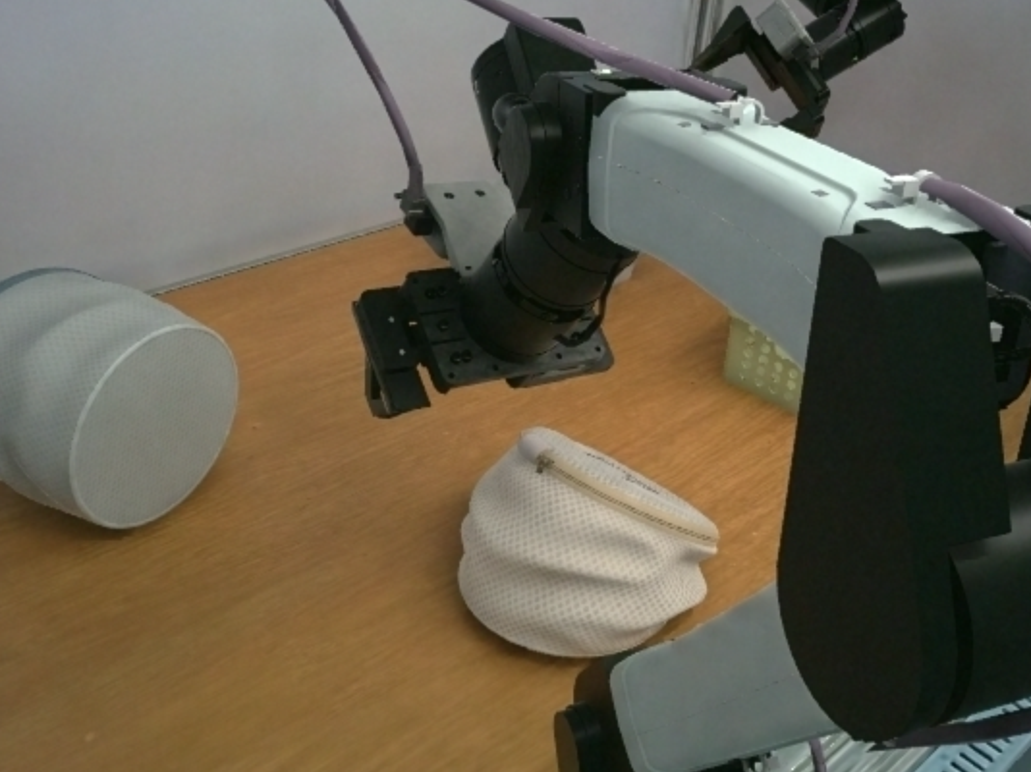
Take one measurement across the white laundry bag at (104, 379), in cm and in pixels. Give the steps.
Physical size ≈ 15.5 cm
Edges: (61, 509), (134, 289)
Size in pixels = √((134 − 61)² + (509 − 289)²) = 232 px
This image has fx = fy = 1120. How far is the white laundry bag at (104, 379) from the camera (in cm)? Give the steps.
Distance = focal length × physical size ÷ size in pixels = 1120 × 15.5 ÷ 232 = 74.8 cm
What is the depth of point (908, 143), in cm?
135.1
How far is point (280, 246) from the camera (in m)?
1.189
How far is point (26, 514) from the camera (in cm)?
80.1
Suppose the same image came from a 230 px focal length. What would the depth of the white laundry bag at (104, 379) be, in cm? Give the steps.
Distance = focal length × physical size ÷ size in pixels = 230 × 15.5 ÷ 232 = 15.4 cm
